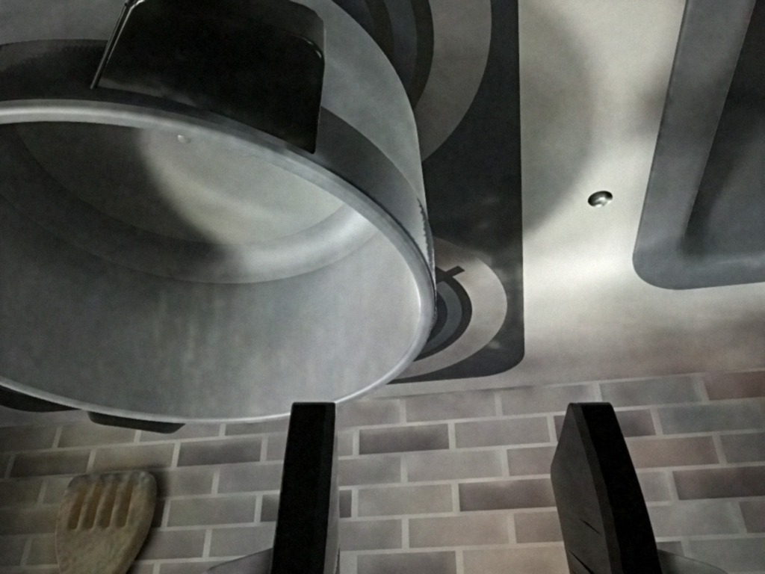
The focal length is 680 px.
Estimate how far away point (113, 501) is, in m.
0.32
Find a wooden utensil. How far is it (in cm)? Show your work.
Location: (98, 506)
Opposite edges: (56, 522), (151, 522)
Size in pixels = 151 - 56 = 95 px
Physical size ≈ 4.5 cm
Depth = focal length · physical size / size in pixels = 680 · 4.5 / 95 = 32.2 cm
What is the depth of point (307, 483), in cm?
9.8
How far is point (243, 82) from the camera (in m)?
0.10
